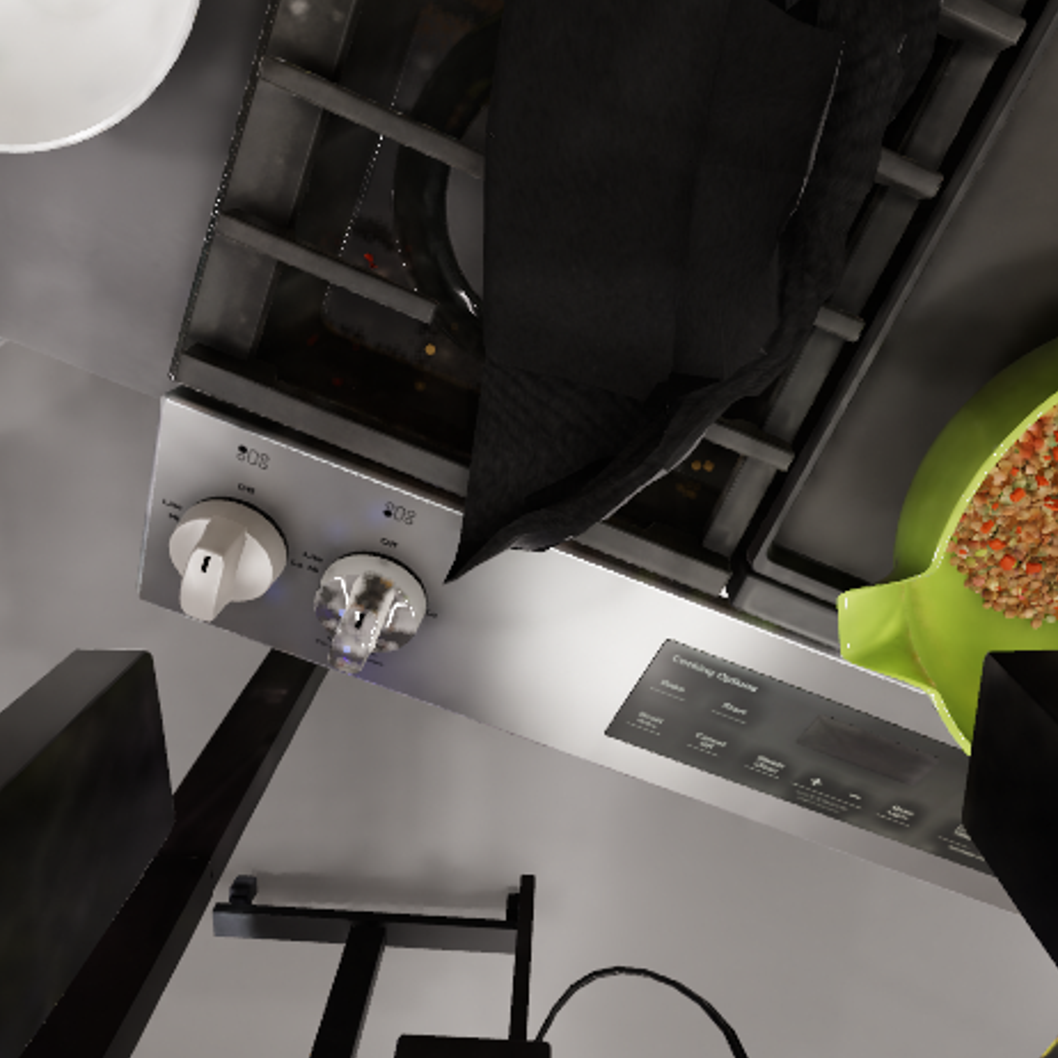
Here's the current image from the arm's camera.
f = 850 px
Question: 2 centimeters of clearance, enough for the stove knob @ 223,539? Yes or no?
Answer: No

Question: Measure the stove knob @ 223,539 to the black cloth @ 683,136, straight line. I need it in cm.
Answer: 25

